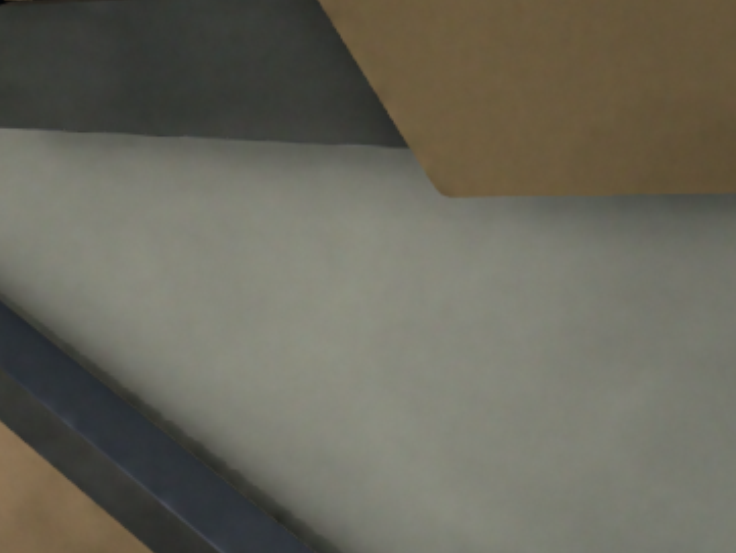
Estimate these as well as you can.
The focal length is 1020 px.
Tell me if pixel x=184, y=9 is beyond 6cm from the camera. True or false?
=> True.
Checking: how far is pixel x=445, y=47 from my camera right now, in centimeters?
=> 10.7cm.
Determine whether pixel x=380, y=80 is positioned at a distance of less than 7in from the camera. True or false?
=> True.
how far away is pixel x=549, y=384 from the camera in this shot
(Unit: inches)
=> 5.8in.
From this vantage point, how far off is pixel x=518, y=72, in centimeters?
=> 10.3cm.
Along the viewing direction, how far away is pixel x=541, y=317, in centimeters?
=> 14.2cm.
